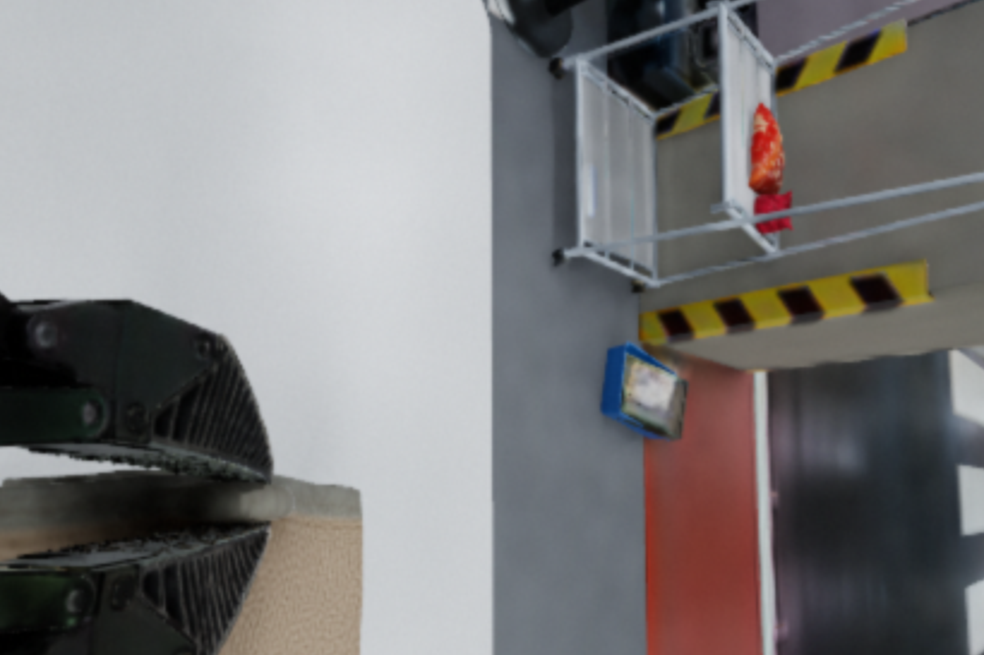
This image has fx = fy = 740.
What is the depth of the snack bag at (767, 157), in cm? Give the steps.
True size ≈ 21.1 cm
Edges: (765, 194), (770, 110)
Size in the image = sqrt((770 - 765)^2 + (194 - 110)^2) = 84 px
Depth = focal length * true size / size in the image = 740 * 21.1 / 84 = 185.9 cm
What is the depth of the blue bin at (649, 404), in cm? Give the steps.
True size ≈ 23.2 cm
Edges: (639, 433), (649, 355)
Size in the image = sqrt((649 - 639)^2 + (433 - 355)^2) = 79 px
Depth = focal length * true size / size in the image = 740 * 23.2 / 79 = 217.3 cm
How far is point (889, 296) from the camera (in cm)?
180.1
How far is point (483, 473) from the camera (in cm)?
55.2
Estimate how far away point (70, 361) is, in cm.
11.5
